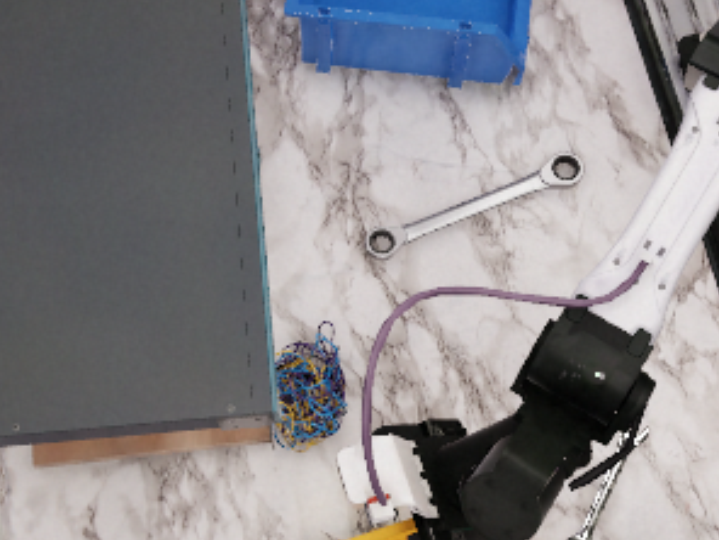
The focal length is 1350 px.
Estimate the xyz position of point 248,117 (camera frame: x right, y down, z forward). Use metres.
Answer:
(-0.085, -0.116, 1.027)

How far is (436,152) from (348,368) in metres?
0.245

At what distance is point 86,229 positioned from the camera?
99.8 centimetres

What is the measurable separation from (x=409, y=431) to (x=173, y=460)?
29.3cm

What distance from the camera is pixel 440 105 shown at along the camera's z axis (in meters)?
1.389

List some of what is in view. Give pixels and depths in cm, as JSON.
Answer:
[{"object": "ratchet wrench", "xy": [540, 178], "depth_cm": 134.9}, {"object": "silver open-end wrench", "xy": [615, 470], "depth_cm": 124.9}]

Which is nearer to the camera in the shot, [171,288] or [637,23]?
[171,288]

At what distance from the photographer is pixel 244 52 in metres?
1.043

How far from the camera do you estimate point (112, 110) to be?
40.43 inches

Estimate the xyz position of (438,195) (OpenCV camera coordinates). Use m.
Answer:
(0.078, -0.074, 1.353)

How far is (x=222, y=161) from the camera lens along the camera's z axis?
3.332 ft

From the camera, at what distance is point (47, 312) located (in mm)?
979

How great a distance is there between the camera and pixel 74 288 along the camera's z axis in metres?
0.985

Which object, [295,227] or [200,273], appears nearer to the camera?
[200,273]

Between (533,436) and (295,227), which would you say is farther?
(295,227)

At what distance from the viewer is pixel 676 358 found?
1.295 meters

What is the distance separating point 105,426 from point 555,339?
0.324m

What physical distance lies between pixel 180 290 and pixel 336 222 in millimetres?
376
